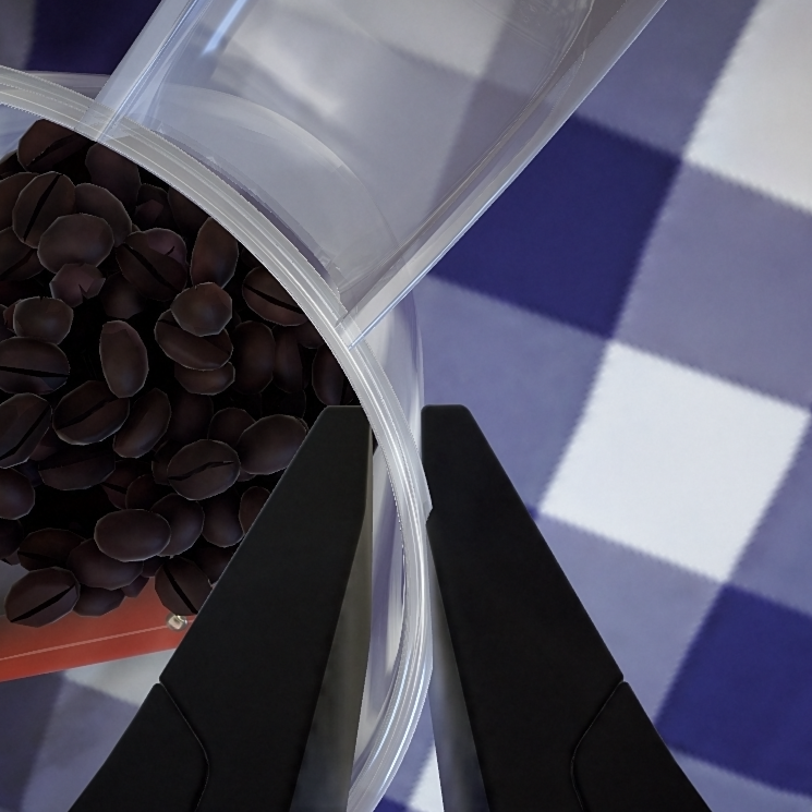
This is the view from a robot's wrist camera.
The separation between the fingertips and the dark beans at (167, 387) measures five centimetres.
